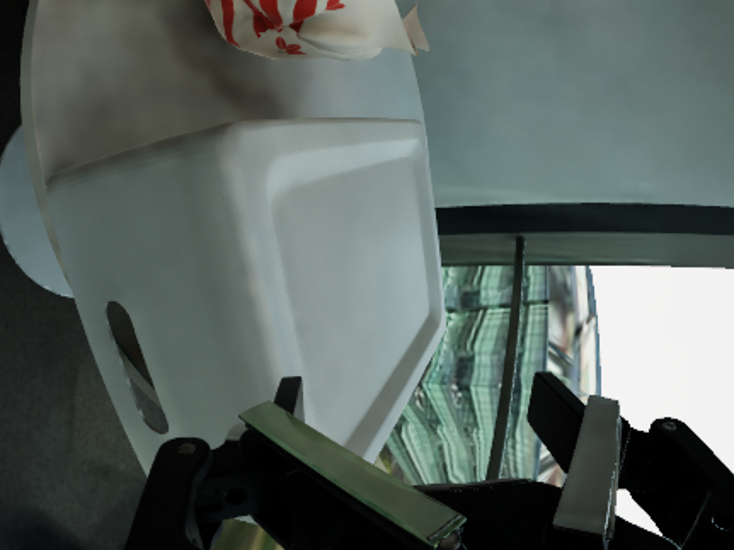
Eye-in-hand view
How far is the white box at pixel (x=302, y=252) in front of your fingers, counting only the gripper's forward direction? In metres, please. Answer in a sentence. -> Depth-wise, along the approach, the white box at pixel (x=302, y=252) lies in front of the fingers by 0.114 metres.
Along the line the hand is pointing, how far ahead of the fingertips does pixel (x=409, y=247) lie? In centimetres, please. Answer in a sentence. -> Measured along the approach axis, the fingertips are short of pixel (x=409, y=247) by 30.1 centimetres.
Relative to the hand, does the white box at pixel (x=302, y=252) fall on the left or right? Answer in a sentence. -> Relative to the end effector, the white box at pixel (x=302, y=252) falls on the left.
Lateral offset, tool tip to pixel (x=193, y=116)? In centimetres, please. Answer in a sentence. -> To be in line with pixel (x=193, y=116), the fingertips should slide 16.2 centimetres to the left.
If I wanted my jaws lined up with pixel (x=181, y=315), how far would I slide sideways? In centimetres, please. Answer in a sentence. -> I need to move sideways to line up with pixel (x=181, y=315), and the move is 11.7 centimetres to the left.
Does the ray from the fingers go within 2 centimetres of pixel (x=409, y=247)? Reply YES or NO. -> NO
